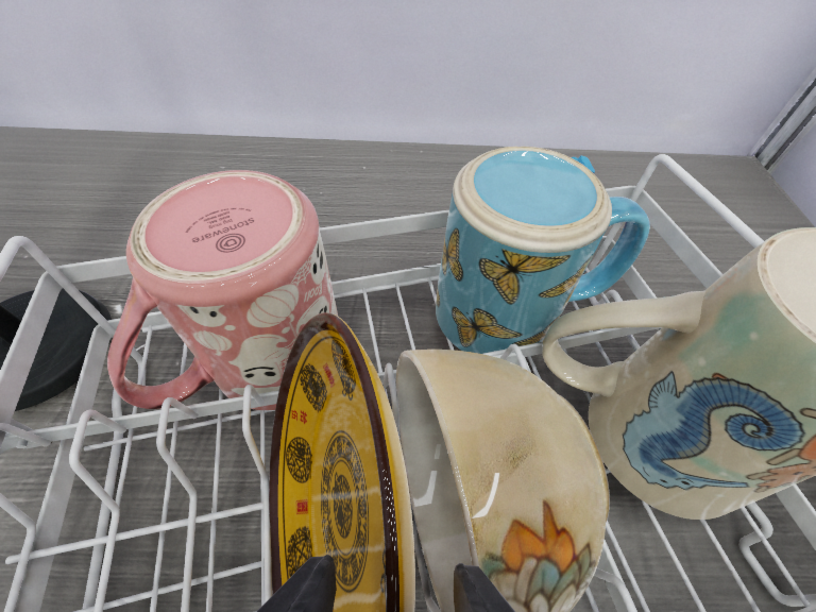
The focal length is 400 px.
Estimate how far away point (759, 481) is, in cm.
17.5
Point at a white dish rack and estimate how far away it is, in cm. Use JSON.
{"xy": [17, 430], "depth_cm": 19.4}
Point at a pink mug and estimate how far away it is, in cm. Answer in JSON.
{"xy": [189, 266], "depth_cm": 17.1}
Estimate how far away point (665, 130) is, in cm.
54.6
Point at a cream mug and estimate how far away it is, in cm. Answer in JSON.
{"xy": [686, 390], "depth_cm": 17.6}
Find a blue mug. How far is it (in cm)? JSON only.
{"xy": [529, 220], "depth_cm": 20.3}
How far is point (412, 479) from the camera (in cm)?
21.7
